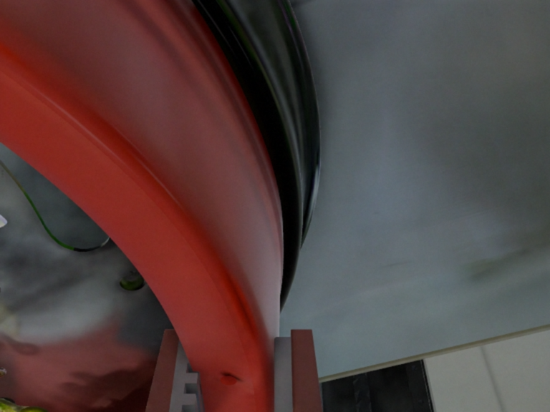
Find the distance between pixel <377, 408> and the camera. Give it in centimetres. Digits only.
68.1
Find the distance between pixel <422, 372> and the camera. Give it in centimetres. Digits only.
65.2
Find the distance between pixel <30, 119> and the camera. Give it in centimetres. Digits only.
7.7
